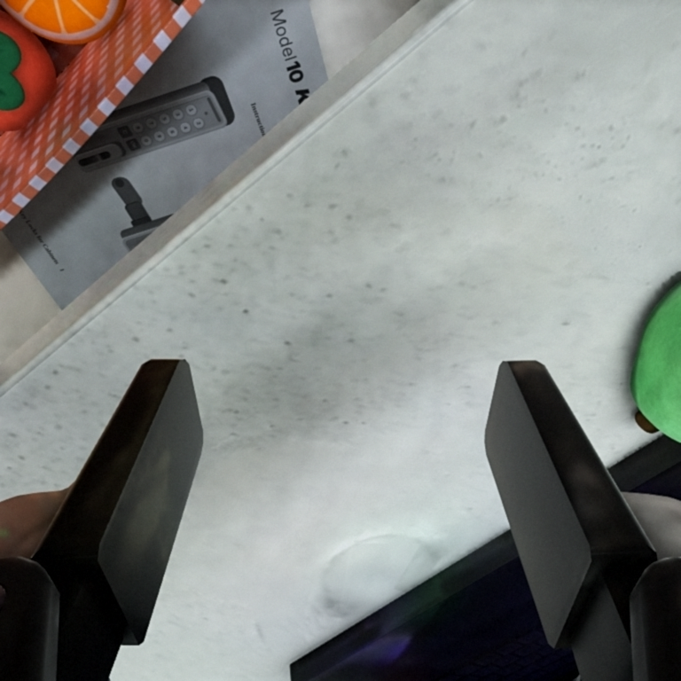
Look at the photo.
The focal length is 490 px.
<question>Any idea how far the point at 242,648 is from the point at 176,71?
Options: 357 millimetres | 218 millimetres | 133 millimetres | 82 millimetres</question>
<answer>357 millimetres</answer>
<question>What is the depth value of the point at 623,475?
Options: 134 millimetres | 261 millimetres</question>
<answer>261 millimetres</answer>
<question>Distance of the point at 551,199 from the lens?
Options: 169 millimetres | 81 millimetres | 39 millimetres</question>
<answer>169 millimetres</answer>
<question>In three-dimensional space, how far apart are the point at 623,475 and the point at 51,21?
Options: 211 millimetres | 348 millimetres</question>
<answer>348 millimetres</answer>
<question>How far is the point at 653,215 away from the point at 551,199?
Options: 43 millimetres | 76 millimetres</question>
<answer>43 millimetres</answer>
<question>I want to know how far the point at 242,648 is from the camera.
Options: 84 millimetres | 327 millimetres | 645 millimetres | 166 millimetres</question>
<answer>327 millimetres</answer>
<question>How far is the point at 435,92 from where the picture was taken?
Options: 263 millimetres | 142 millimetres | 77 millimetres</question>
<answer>142 millimetres</answer>
